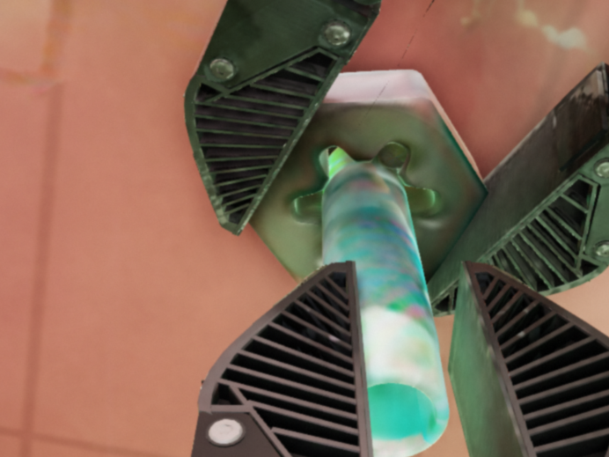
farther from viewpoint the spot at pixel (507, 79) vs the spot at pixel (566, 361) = spot at pixel (507, 79)
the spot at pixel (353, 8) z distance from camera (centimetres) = 13.4
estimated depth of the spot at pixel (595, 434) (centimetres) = 10.5
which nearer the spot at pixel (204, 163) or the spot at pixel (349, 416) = spot at pixel (349, 416)
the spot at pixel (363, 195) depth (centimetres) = 17.2
